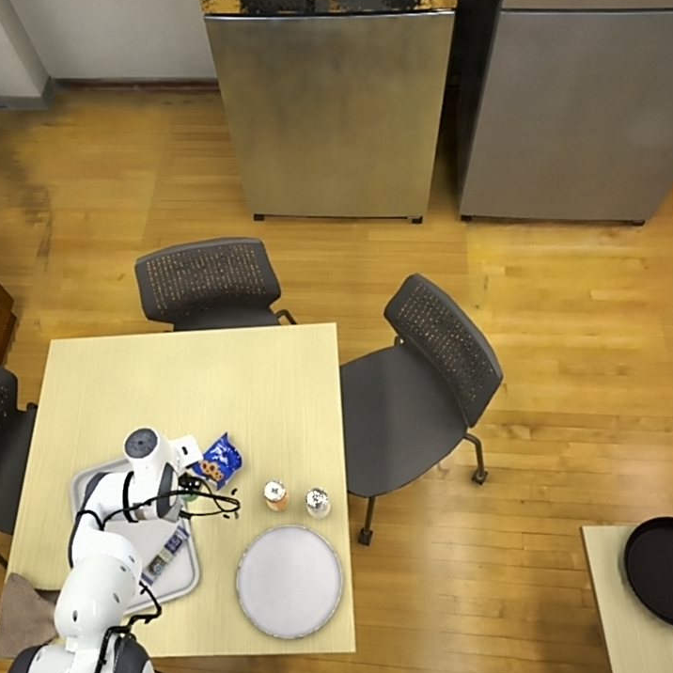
The scene depth at the nut bar seen at (x=180, y=536) is 1.65 metres.
The estimated depth of point (x=9, y=320) from the camera is 2.77 metres.
The z-distance from the camera to the blue snack bag seen at (x=211, y=466) is 1.70 metres.
The segment joining the nut bar seen at (x=180, y=536) and point (x=73, y=281) has a length of 1.70 metres.
Between point (x=258, y=658) and the dark frying pan seen at (x=667, y=553), the one lying at greater depth is point (x=258, y=658).
In this image, the depth of the round plate seen at (x=287, y=568) is roughly 1.62 metres.
Looking through the camera, point (x=657, y=406) is about 2.56 metres away.
